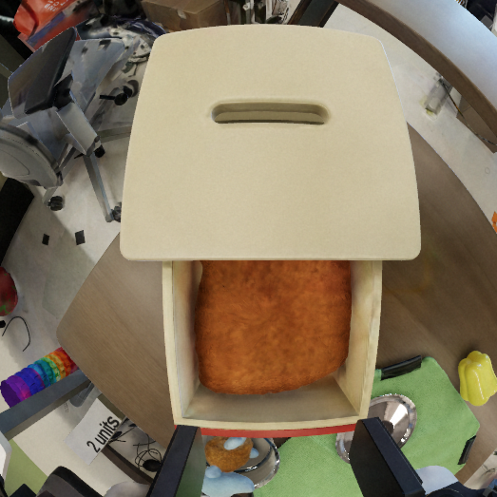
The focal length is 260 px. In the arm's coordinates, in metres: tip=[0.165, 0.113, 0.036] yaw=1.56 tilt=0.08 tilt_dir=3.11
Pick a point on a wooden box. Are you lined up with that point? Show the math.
Wooden box: at (231, 104)
Going straight down, the gripper lands at: (271, 367)
Gap right in the picture ≈ -0.022 m
Gap up in the picture ≈ 0.145 m
Picture right, in the arm's axes = (cos(yaw), sin(yaw)) = (cos(1.56), sin(1.56)) = (0.011, 1.000)
Picture up, in the arm's axes = (-sin(yaw), cos(yaw)) = (-1.000, 0.011)
Move = gap right × picture right + gap up × picture up = -0.022 × (0.011, 1.000) + 0.145 × (-1.000, 0.011) = (-0.145, -0.020) m
New position = tip + move = (0.165, 0.113) + (-0.145, -0.020) = (0.020, 0.093) m
Length of the move = √((-0.145)² + (-0.020)²) = 0.146 m
Lined up (within 0.02 m)? 0.146 ≥ 0.02, so no
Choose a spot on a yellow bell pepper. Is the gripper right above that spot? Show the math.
Yellow bell pepper: at (478, 377)
Going straight down, the gripper lands at: (271, 367)
Gap right in the picture ≈ 0.226 m
Gap up in the picture ≈ -0.055 m
Picture right, in the arm's axes = (cos(yaw), sin(yaw)) = (cos(1.56), sin(1.56)) = (0.011, 1.000)
Picture up, in the arm's axes = (-sin(yaw), cos(yaw)) = (-1.000, 0.011)
Move = gap right × picture right + gap up × picture up = 0.226 × (0.011, 1.000) + (-0.055) × (-1.000, 0.011) = (0.057, 0.225) m
New position = tip + move = (0.165, 0.113) + (0.057, 0.225) = (0.222, 0.338) m
Length of the move = √(0.057² + 0.225²) = 0.232 m
Lined up (within 0.02 m)? 0.232 ≥ 0.02, so no
